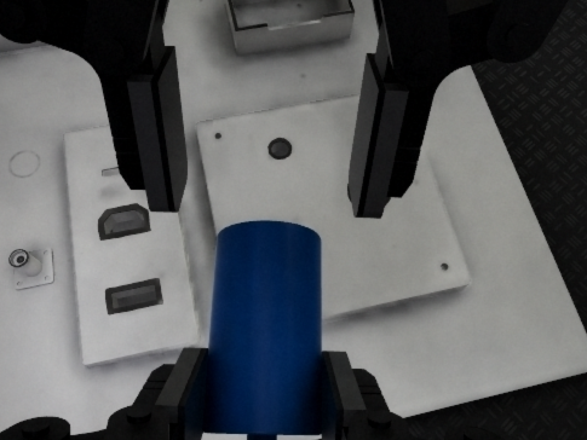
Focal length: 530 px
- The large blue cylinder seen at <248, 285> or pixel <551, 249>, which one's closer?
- I'd say the large blue cylinder seen at <248, 285>.
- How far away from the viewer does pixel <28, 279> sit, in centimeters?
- Roughly 24.1 cm.
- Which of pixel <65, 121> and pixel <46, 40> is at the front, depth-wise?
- Pixel <46, 40> is in front.
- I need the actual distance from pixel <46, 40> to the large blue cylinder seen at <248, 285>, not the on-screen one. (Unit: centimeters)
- That's roughly 7.7 cm.
